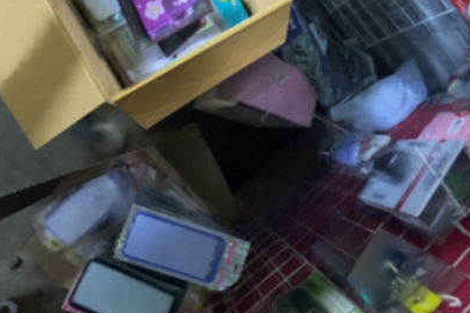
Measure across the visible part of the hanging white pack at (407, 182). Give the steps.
Real size ≈ 12.7 cm
Edge pixels: (390, 212), (435, 138)
Size in the image = √((435 − 390)² + (212 − 138)²) = 87 px
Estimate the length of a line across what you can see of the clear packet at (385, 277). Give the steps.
Real size ≈ 11.4 cm
Edge pixels: (358, 260), (435, 308)
Size in the image = √((435 − 358)² + (308 − 260)²) = 91 px
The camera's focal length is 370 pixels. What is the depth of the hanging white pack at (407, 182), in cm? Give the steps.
Depth = focal length × real size / size in the image = 370 × 12.7 / 87 = 54.0 cm
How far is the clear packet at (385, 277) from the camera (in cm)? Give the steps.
Depth = focal length × real size / size in the image = 370 × 11.4 / 91 = 46.4 cm
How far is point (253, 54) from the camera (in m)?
0.497
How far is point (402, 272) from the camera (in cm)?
47.1
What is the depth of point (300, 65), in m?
0.935
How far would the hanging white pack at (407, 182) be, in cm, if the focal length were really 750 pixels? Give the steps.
Depth = focal length × real size / size in the image = 750 × 12.7 / 87 = 109.5 cm
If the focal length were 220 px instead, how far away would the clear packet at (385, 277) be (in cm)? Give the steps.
Depth = focal length × real size / size in the image = 220 × 11.4 / 91 = 27.6 cm
